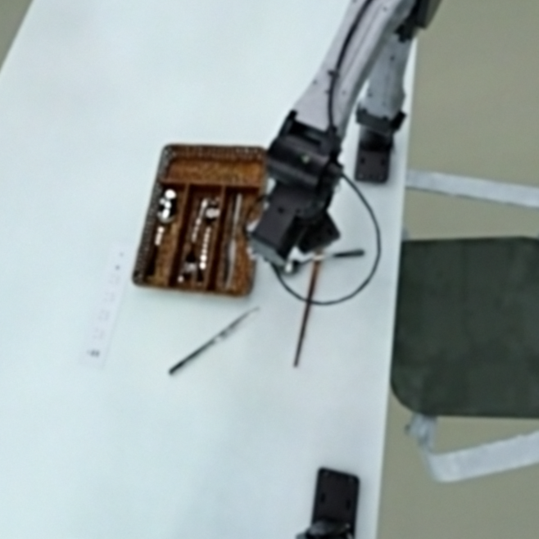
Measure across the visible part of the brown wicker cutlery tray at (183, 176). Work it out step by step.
Actual size ≈ 33.4 cm
Opposite edges: (190, 293), (211, 143)
Apparent size = sqrt((211 - 190)^2 + (293 - 143)^2) = 151 px
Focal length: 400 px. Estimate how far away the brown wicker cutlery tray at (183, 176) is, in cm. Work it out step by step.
Depth = focal length * actual size / apparent size = 400 * 33.4 / 151 = 88.5 cm
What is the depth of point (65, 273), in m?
0.880
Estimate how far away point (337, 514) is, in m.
0.632
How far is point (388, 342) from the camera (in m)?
0.727
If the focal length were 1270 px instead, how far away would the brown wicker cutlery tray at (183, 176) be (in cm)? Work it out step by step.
Depth = focal length * actual size / apparent size = 1270 * 33.4 / 151 = 280.9 cm
